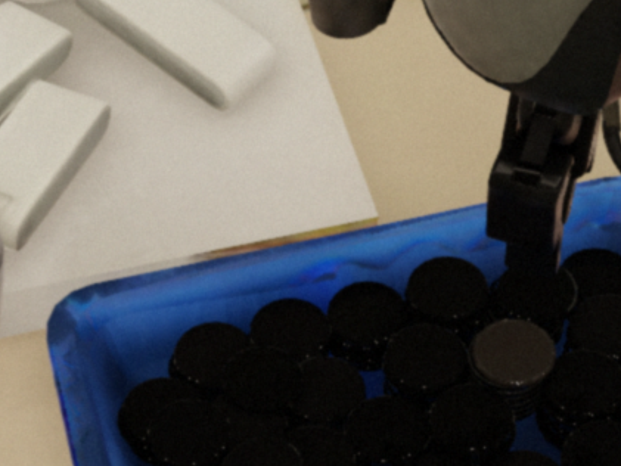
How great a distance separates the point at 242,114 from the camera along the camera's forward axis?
1344 mm

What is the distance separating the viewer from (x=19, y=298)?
127.9 centimetres

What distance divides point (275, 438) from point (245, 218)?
0.121 meters

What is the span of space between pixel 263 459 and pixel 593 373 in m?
0.152

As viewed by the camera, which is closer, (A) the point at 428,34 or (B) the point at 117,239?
(B) the point at 117,239

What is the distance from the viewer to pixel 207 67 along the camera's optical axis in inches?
52.43

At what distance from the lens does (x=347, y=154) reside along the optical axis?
4.360 feet

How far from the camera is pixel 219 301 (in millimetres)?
1287

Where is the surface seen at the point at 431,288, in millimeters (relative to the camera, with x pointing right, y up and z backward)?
(55, -25, -1279)

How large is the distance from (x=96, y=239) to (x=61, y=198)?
0.031 m

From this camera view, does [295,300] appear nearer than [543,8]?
No

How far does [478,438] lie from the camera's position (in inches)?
48.33

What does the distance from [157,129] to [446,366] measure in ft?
0.629

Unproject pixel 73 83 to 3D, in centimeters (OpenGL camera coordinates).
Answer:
(-11.4, 7.2, -135.5)

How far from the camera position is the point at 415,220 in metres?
1.296

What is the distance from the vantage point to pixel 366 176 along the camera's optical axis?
53.70 inches
